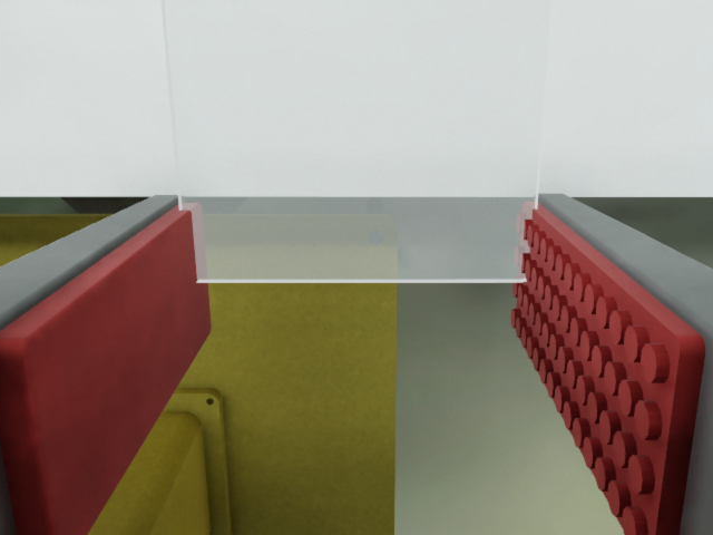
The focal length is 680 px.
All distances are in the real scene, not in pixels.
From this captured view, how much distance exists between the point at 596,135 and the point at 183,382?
56.6 centimetres

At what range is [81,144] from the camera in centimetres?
11.9

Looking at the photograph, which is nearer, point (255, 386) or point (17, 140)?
point (17, 140)

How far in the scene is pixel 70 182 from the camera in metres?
0.121

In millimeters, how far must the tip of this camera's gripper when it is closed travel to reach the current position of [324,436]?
559

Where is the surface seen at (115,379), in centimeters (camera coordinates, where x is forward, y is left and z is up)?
(7.0, 2.4, -1.1)

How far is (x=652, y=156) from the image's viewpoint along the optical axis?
11.7 cm

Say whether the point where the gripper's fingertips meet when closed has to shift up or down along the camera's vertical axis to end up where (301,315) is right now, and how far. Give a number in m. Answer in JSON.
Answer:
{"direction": "down", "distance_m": 0.043}

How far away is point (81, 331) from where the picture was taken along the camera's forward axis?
62 mm

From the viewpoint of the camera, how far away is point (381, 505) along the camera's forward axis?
664mm

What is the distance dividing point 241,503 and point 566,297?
64.3 centimetres

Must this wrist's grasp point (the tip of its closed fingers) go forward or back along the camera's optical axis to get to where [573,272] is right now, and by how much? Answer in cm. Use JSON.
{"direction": "back", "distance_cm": 3.3}

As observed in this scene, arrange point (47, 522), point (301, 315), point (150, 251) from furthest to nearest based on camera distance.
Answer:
point (301, 315), point (150, 251), point (47, 522)

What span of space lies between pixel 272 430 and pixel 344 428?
0.068 m

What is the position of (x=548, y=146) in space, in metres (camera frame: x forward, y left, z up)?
(0.117, -0.033, 0.021)

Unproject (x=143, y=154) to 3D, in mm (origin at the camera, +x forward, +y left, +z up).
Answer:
(119, 37, 20)

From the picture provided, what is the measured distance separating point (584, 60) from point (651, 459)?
0.255ft

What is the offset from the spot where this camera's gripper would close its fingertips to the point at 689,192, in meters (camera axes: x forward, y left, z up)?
(0.011, -0.059, 0.013)

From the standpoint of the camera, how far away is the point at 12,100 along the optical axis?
0.117 metres

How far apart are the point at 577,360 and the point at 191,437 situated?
56.6 centimetres

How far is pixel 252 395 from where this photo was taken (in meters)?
0.632

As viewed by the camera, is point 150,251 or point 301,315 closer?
point 150,251

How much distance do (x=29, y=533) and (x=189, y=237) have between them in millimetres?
49

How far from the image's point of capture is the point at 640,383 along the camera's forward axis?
0.190 feet

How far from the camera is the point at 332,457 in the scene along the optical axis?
0.650 meters

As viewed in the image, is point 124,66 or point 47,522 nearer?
point 47,522

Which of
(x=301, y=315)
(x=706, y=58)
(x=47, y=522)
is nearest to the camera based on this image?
(x=47, y=522)
